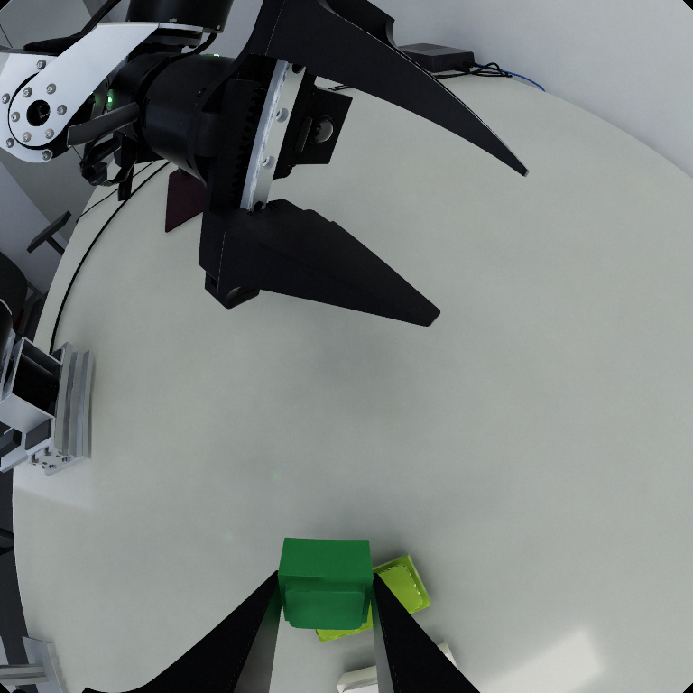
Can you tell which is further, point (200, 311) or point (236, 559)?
point (200, 311)

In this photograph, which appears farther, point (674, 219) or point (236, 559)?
point (674, 219)

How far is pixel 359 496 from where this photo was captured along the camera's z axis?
18.9cm

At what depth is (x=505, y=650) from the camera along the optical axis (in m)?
0.12

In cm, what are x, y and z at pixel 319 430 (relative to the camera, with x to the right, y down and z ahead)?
(-1.8, 5.6, 21.7)

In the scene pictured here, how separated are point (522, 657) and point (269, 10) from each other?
312 mm

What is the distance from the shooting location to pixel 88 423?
0.27 meters

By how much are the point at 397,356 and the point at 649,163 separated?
51.5 centimetres

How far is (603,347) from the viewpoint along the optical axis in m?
0.20

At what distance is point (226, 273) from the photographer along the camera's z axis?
118 millimetres

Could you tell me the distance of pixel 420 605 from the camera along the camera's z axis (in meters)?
0.13

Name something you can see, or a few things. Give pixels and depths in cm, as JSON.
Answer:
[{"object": "small green toy brick", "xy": [323, 569], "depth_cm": 9.4}]

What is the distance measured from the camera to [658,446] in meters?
0.15

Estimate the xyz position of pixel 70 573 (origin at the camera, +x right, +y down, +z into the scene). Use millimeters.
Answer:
(-259, 213, 183)

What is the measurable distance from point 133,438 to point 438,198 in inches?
14.87

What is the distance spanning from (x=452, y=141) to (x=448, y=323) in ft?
1.01

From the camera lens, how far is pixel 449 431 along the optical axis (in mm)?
198

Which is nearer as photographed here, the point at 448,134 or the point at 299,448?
the point at 299,448
